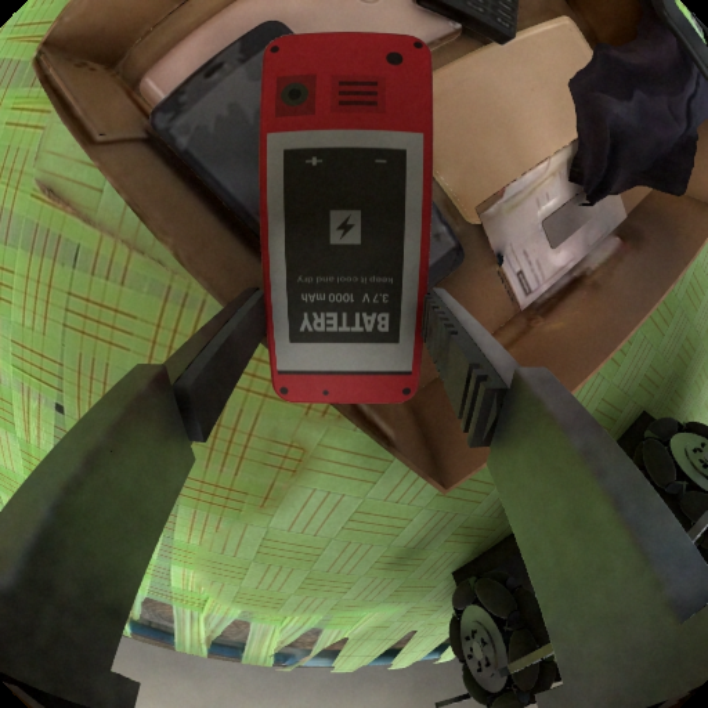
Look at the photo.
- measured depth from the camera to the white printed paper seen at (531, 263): 17.6 centimeters
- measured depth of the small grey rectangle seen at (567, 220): 16.5 centimeters
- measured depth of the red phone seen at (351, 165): 7.5 centimeters
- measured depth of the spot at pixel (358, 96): 6.7 centimeters
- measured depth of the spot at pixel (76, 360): 16.1 centimeters
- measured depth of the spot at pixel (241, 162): 12.0 centimeters
